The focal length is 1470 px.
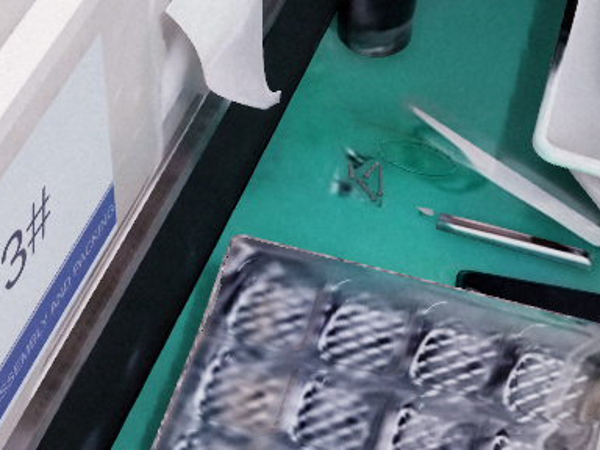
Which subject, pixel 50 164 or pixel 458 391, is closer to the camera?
pixel 50 164

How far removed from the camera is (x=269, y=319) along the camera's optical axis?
1129 millimetres

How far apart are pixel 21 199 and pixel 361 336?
1.295 feet

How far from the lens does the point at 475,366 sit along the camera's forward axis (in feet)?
3.63

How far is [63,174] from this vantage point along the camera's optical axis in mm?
843

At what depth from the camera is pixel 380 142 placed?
1327 mm

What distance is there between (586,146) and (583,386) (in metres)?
0.26

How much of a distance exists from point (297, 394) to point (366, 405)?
52 mm

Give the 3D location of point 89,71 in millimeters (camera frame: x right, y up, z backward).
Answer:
(-119, 87, -834)

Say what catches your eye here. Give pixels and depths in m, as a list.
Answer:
- shiny silver bar (567, 258): 1.245 m

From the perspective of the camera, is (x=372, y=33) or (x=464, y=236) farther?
(x=372, y=33)

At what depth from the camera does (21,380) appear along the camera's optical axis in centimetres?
88.0

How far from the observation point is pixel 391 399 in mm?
1083

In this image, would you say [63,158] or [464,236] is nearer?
[63,158]

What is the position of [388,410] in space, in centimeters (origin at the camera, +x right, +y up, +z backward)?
(6.5, -13.6, -107.9)

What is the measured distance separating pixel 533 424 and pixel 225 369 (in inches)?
9.14

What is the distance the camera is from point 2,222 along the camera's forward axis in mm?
779

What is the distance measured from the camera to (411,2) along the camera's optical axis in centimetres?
135.8
